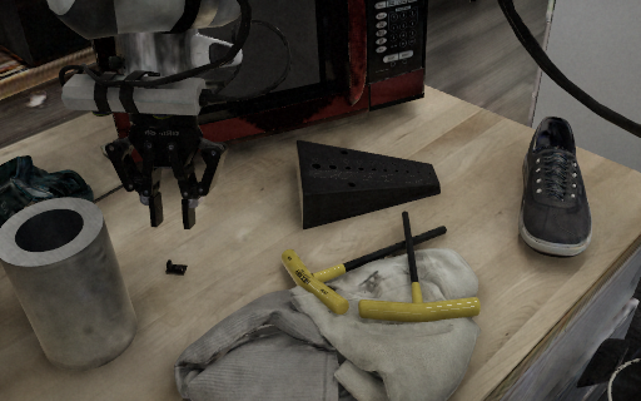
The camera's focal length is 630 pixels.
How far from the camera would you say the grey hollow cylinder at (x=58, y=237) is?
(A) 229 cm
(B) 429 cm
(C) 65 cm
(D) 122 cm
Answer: C
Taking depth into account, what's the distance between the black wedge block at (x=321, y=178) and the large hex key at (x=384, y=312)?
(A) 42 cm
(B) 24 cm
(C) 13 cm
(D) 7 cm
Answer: B
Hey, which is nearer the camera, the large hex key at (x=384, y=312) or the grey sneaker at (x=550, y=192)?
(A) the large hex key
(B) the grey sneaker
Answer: A
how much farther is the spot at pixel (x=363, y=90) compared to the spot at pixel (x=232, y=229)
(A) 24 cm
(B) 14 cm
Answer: B
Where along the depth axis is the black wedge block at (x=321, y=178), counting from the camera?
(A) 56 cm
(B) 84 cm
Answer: B
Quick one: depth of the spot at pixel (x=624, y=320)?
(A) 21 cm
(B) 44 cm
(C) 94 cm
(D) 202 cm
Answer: C
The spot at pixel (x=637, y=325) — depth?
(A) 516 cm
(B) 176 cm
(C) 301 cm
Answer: B
